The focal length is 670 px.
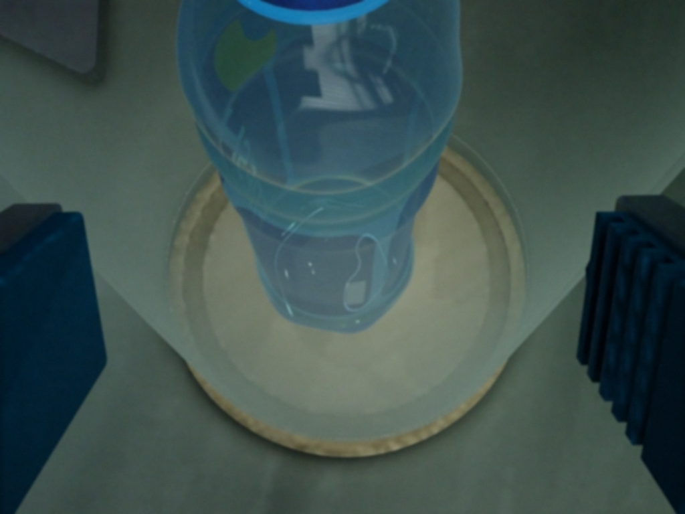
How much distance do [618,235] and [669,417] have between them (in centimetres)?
2.1

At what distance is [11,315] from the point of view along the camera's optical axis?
0.063 meters

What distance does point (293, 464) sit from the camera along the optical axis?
0.956ft

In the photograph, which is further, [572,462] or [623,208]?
[572,462]

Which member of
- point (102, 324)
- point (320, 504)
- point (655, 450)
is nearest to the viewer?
point (655, 450)

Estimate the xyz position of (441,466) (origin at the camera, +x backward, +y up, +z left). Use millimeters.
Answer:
(-290, -91, -43)

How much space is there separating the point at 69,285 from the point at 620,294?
0.062 metres

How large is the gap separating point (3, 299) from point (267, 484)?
0.246 meters

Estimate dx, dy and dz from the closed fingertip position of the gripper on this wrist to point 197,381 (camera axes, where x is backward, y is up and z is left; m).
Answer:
(-0.220, -0.053, 0.066)

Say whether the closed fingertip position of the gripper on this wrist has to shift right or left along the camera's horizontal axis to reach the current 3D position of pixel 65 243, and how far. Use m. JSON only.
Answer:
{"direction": "left", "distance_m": 0.031}

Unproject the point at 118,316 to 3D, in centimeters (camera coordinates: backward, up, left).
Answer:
(-31.6, -2.8, 10.6)

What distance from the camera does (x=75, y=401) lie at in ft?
0.254

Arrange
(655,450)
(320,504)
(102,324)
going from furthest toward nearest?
(102,324) > (320,504) > (655,450)

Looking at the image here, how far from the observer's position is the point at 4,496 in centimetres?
6.1

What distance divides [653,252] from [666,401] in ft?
0.048

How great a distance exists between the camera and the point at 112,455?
294 mm

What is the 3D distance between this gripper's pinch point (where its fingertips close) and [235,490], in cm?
23.0

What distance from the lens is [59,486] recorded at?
0.289 m

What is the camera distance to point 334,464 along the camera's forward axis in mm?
291

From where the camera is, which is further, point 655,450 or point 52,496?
point 52,496

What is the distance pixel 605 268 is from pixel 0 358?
6.4 centimetres

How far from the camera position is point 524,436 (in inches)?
11.59

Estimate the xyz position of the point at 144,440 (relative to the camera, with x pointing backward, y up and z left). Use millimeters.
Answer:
(-296, -81, 88)

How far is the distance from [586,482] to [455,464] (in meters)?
0.056

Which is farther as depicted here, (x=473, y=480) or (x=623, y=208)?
(x=473, y=480)

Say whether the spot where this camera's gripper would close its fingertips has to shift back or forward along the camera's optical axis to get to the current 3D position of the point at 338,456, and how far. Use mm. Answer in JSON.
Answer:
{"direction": "forward", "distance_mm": 208}

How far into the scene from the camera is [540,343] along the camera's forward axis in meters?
0.309
